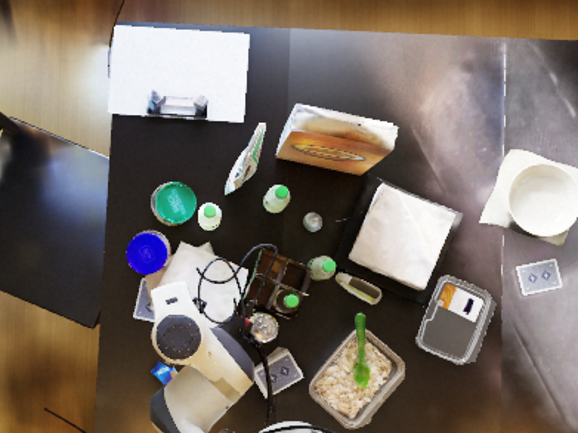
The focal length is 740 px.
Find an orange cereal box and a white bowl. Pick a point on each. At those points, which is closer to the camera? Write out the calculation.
Orange cereal box: at (302, 136), depth ≈ 139.0 cm
White bowl: at (532, 194), depth ≈ 161.5 cm
Compare the depths: 139.0 < 161.5
Closer: orange cereal box
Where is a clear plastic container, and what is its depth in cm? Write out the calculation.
Position in the image: (451, 306)
Opposite edges: (442, 357), (470, 283)
Apparent span = √((470 − 442)² + (357 − 283)²) = 79 px
Real span ≈ 17.1 cm
Depth = focal length × real span ÷ apparent span = 740 × 17.1 ÷ 79 = 160.2 cm
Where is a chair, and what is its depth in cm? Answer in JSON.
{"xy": [34, 241], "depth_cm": 189.7}
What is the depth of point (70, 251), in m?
1.90
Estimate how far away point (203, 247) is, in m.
1.61
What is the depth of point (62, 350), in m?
2.34
